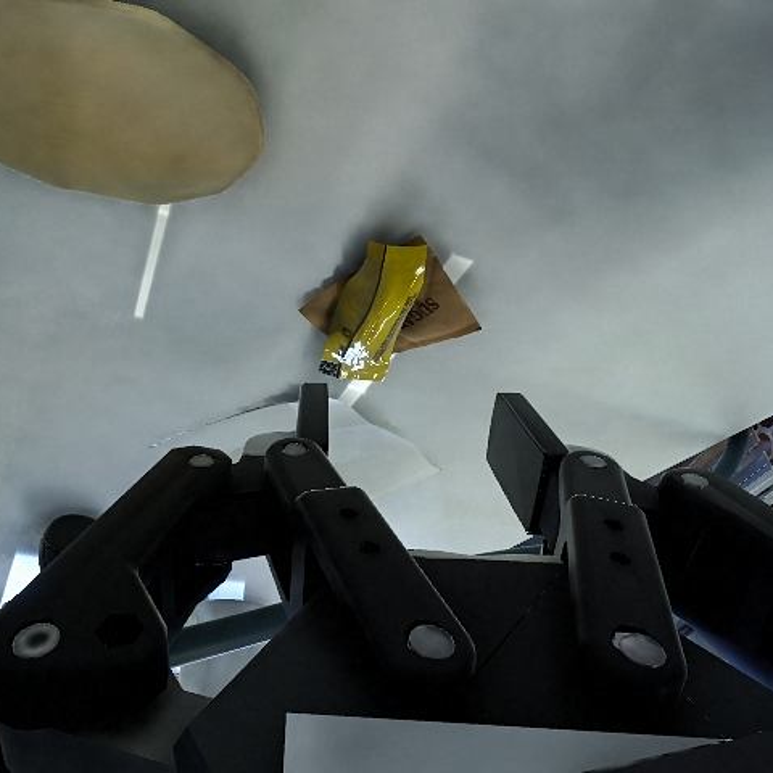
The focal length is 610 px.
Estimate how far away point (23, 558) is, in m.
0.50
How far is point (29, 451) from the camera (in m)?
0.34
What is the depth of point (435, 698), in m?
0.07
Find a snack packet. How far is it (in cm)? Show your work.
Location: (377, 329)
Opposite edges: (341, 296), (404, 321)
Size in the image = √((404 - 341)² + (321 - 296)²) = 68 px
True size ≈ 2.5 cm
Distance from the camera = focal length · true size / size in the image = 610 · 2.5 / 68 = 22.4 cm
